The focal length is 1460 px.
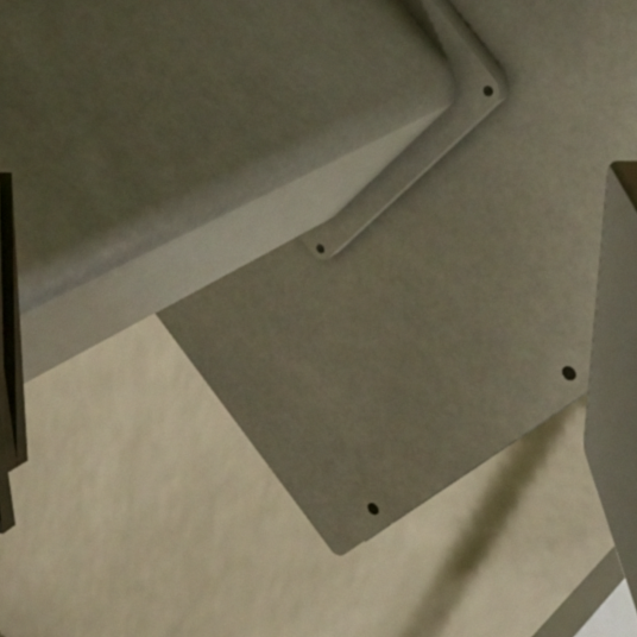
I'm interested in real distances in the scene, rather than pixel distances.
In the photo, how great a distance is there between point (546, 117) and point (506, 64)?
0.037 meters

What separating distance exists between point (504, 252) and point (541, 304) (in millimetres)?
38

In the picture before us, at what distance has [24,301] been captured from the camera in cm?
58.2

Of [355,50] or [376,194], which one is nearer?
[355,50]

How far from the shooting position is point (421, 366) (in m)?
0.940

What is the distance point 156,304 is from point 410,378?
0.764 ft

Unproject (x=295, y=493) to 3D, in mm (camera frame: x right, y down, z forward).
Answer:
(-17, 126, 1050)

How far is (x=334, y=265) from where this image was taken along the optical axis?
3.121 feet

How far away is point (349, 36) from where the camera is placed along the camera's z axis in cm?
79.0

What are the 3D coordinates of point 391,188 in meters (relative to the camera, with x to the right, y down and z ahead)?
(0.044, -0.079, 0.887)

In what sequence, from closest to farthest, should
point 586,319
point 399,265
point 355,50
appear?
point 355,50 → point 586,319 → point 399,265

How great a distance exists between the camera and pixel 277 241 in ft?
2.820

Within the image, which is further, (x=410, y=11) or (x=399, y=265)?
(x=399, y=265)

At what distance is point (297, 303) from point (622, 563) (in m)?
0.904

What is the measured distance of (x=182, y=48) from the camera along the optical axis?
0.705m

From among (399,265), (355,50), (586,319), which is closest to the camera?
(355,50)

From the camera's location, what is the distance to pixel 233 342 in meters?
1.031

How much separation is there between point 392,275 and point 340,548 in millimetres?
227

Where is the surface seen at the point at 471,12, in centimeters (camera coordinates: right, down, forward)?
(8.6, -17.3, 82.5)

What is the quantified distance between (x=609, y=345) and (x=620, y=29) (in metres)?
0.726

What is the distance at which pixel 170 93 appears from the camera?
68.3 centimetres

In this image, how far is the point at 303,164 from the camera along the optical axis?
2.376ft
